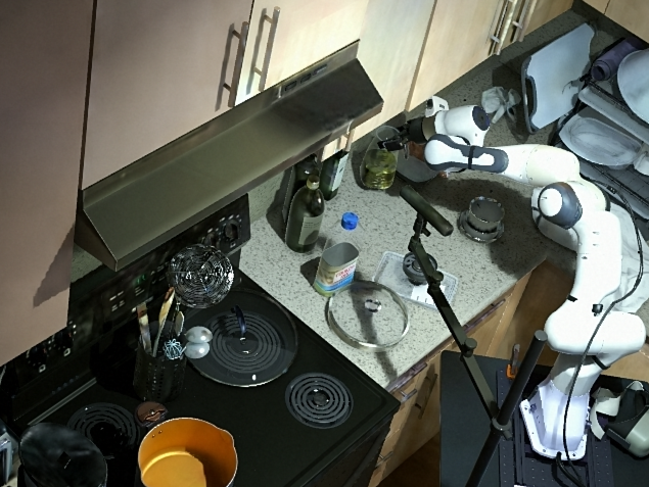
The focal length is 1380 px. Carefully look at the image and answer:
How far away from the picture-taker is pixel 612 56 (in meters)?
4.048

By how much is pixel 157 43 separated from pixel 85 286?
94.4 cm

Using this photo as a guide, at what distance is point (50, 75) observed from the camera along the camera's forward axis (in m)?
2.219

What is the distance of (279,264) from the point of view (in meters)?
3.786

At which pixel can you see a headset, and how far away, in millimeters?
[646,422], 3633 millimeters

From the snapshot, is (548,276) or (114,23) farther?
(548,276)

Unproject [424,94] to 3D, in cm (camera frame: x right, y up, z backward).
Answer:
(24.9, 37.1, -342.8)

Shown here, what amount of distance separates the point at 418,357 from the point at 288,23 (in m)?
1.255

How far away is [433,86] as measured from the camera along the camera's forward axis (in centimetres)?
344.4

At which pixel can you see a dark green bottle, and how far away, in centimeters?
(305, 235), 376.9 centimeters

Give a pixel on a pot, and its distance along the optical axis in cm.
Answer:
(195, 479), 320.6 cm

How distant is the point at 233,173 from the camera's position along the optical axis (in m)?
2.735

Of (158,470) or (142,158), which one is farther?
(158,470)

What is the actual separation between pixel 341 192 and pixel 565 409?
39.35 inches

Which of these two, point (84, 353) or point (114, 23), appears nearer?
point (114, 23)

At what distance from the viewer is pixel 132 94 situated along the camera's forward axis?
2.431m

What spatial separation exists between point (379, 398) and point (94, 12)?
5.133 ft

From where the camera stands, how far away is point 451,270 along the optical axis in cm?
389.0

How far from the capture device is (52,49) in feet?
7.156

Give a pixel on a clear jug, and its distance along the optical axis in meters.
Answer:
(379,166), 3.948 meters

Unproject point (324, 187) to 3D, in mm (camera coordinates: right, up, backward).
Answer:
(0, 161, -3955)
